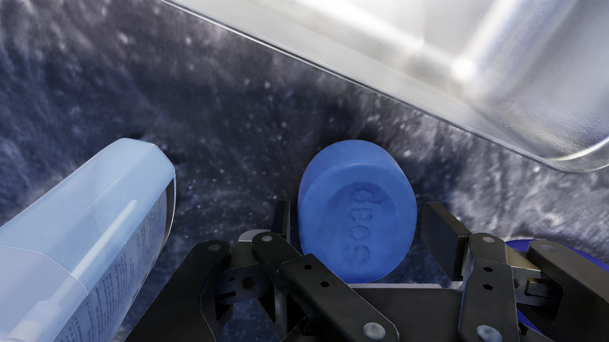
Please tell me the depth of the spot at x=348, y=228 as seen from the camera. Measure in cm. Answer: 14.6 cm.
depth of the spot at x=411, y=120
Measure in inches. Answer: 5.9 in.
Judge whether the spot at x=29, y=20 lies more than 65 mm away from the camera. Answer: Yes.
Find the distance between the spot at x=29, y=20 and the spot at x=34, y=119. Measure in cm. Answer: 4.5 cm.
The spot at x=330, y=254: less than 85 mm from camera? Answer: No.
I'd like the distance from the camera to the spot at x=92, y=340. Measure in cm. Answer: 9.8 cm.
